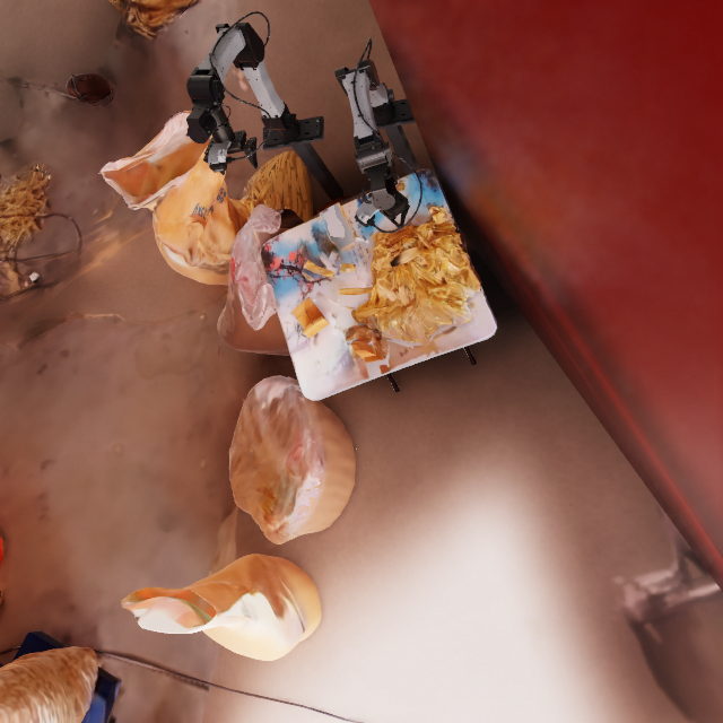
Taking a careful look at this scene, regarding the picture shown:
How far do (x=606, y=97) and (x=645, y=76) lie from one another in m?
0.11

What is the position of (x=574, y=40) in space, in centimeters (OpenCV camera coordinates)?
(21.6, -32.6, 73.7)

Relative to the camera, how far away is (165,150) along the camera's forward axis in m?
2.50

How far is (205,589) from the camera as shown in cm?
194.4

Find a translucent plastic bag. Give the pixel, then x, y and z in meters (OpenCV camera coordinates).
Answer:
(267, 221), at (-0.296, -0.439, 2.281)

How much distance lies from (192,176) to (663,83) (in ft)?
6.23

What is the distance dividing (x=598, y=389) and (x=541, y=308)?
26.5 cm

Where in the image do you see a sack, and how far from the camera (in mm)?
[240,612], 1925 mm

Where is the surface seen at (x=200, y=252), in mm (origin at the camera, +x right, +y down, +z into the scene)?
(-565, -383, 2549)

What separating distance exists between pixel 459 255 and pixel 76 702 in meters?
1.93

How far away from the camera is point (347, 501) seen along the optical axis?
251.8 cm

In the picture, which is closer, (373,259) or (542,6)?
(542,6)

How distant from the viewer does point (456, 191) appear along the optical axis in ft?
6.97

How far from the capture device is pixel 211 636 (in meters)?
2.19

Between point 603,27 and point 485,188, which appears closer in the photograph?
point 603,27

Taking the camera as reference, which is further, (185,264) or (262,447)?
(185,264)

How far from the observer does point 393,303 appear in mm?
2098

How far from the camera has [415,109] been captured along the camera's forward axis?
1.91 metres

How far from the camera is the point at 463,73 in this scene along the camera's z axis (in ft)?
4.03
